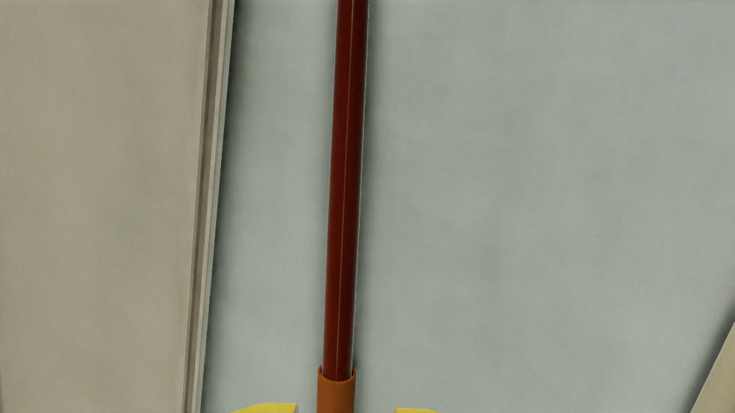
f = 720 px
Which is nearest the camera out of the point at <702, 108> and the point at <219, 408>?
The point at <702, 108>.
Say how far the brown wooden chopstick at <351, 88> is from the point at <416, 79>.
14 millimeters.
Find the real distance, not the image one, between the point at <204, 285> and the point at <662, 80>.
103 millimeters.
